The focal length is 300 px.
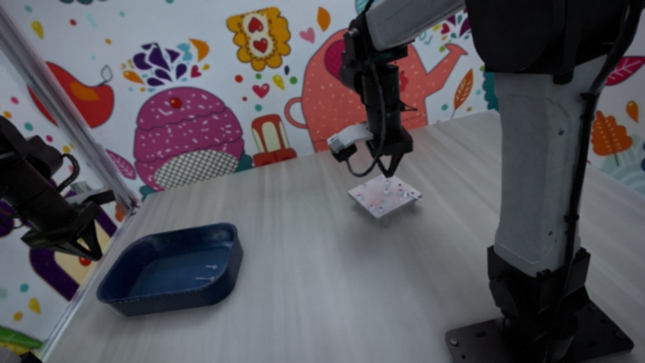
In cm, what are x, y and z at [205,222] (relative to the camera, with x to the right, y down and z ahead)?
(-29.1, 10.1, 74.9)

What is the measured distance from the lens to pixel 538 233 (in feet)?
0.901

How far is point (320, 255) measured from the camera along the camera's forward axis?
0.587m

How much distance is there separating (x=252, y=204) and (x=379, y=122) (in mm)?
420

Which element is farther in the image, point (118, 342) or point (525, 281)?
point (118, 342)

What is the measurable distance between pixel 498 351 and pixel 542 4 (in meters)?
0.379

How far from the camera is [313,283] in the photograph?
1.756 ft

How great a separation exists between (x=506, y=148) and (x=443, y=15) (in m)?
0.146

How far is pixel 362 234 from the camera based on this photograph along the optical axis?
1.994ft

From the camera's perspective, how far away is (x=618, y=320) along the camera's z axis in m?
0.393

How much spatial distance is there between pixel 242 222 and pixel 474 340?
52.0cm

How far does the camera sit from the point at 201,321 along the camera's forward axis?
51.8cm

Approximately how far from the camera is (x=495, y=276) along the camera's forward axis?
33.2 cm

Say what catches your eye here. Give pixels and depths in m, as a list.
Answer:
- blue tray [138, 276]: 0.636 m
- silver metal hardware [368, 195]: 0.644 m

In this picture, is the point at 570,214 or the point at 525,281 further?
the point at 525,281

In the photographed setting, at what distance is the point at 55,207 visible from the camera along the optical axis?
486 millimetres

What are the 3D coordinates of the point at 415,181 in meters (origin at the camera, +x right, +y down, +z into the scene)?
(0.219, 0.001, 0.713)

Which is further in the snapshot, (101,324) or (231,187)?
(231,187)
